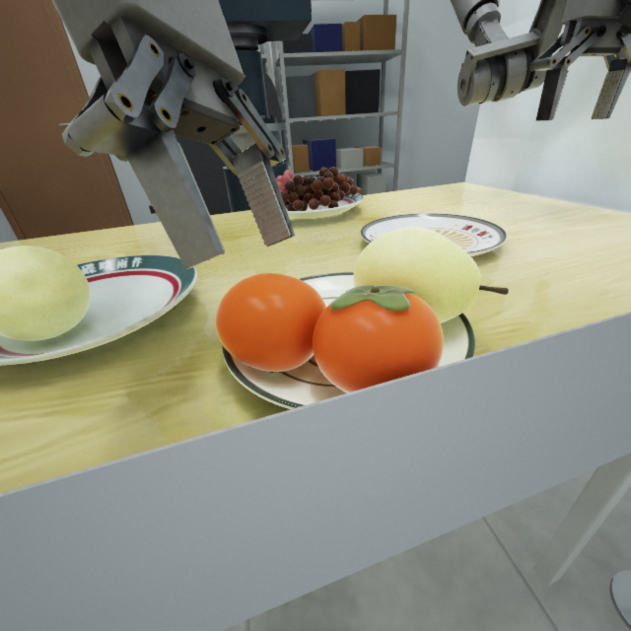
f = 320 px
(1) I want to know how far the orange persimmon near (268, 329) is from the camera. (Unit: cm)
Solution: 17.9 centimeters
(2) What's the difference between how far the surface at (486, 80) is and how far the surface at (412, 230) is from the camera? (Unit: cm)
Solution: 29.8 centimeters
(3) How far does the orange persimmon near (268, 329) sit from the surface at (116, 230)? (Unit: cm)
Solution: 56.7 centimeters
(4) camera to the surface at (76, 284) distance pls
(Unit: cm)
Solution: 25.1 centimeters
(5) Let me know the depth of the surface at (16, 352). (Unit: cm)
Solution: 24.5 centimeters
